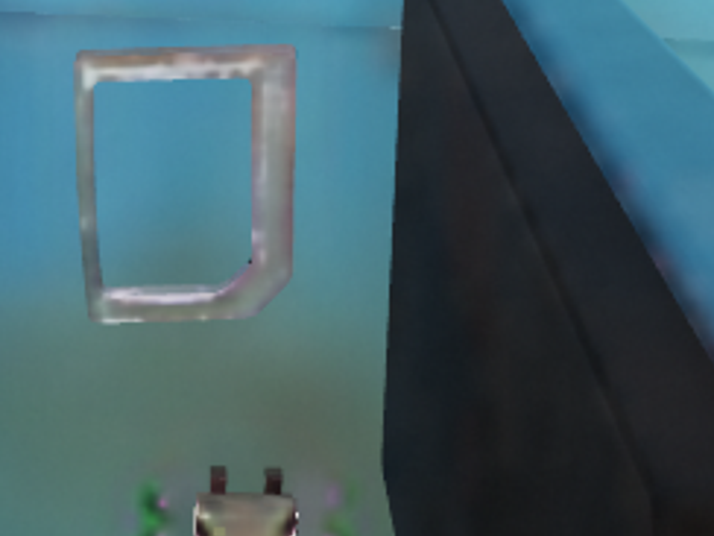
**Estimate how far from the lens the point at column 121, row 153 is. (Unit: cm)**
10.5 centimeters

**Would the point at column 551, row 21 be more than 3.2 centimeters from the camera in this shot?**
yes

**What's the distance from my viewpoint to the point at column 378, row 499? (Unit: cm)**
11.5 centimeters

